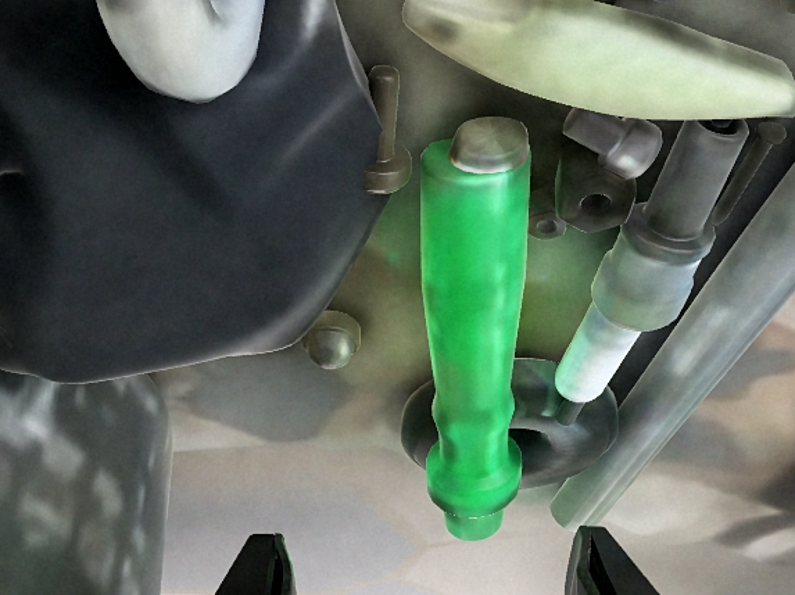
fingertip distance (the spot at x=115, y=117): 6.8 centimeters
the dark grey nut at x=576, y=187 L/R of the fingertips: Right
distance, fingertips to the spark plug: 5.8 centimeters
finger-to-spot at x=717, y=100 gap: 7.0 centimeters
